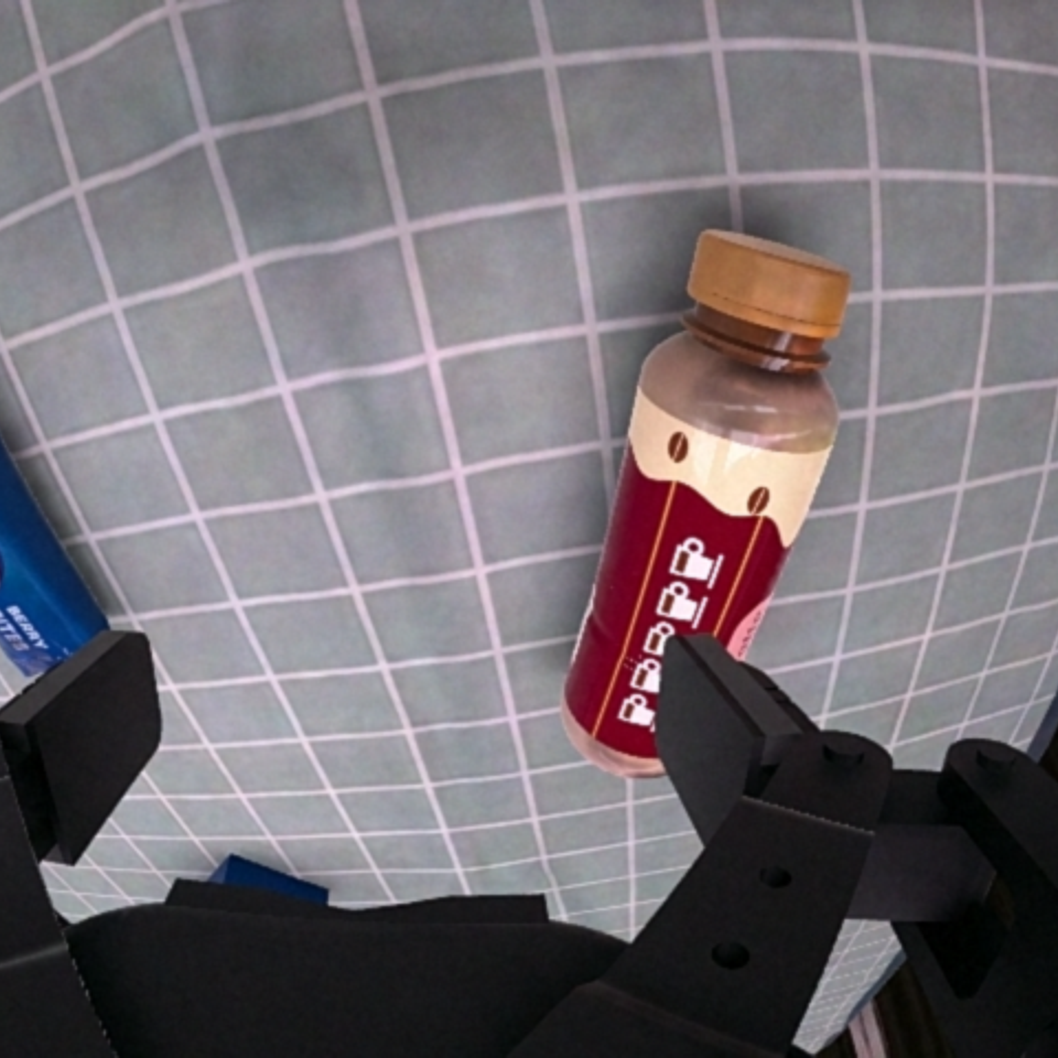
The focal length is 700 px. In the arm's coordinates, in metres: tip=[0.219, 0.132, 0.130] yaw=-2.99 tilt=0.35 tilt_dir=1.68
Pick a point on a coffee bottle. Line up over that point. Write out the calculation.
Coffee bottle: pixel (713, 514)
Going straight down, the gripper lands at: (429, 418)
Gap right in the image ≈ 0.072 m
Gap up in the image ≈ -0.001 m
Image right, in the arm's axes = (cos(yaw), sin(yaw)) = (cos(-2.99), sin(-2.99)) = (-0.989, -0.151)
Image up, in the arm's axes = (-sin(yaw), cos(yaw)) = (0.151, -0.989)
Move = gap right · image right + gap up · image up = 0.072 · (-0.989, -0.151) + (-0.001) · (0.151, -0.989) = (-0.071, -0.010) m
Target = tip + move = (0.219, 0.132) + (-0.071, -0.010) = (0.148, 0.122) m
Length of the move = √((-0.071)² + (-0.010)²) = 0.072 m
Lined up before the move (within 0.02 m)? 0.072 ≥ 0.02, so no
